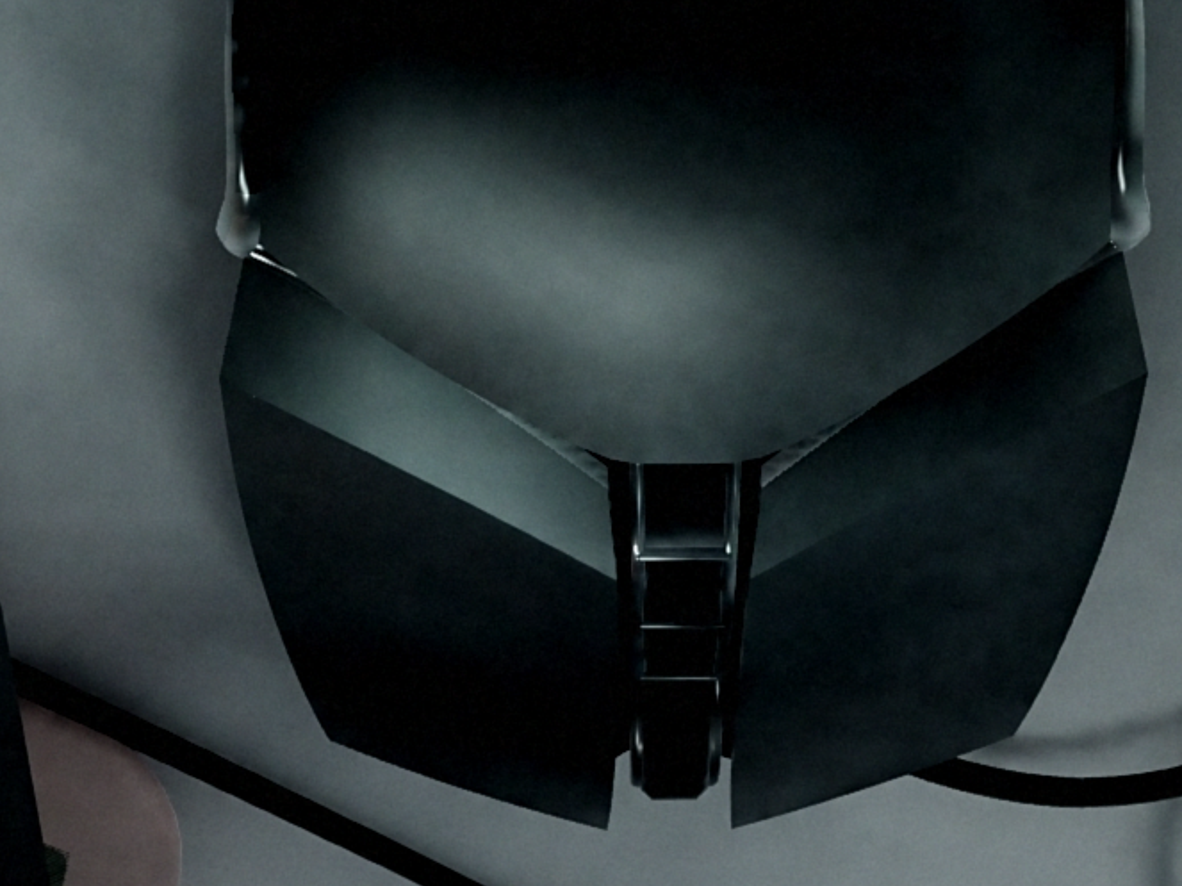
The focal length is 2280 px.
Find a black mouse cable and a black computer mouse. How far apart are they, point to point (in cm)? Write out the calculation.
Black mouse cable: at (152, 737), depth ~ 22.5 cm
Black computer mouse: at (849, 362), depth ~ 14.5 cm
Offset in the image plane ~ 7.1 cm
Depth offset = 22.5 - 14.5 = 8.0 cm
Distance = sqrt(offset in the image plane**2 + depth offset**2) = sqrt(7.1**2 + 8.0**2) = 10.7 cm
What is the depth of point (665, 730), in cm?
17.6
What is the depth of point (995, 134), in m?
0.14
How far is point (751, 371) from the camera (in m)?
0.14
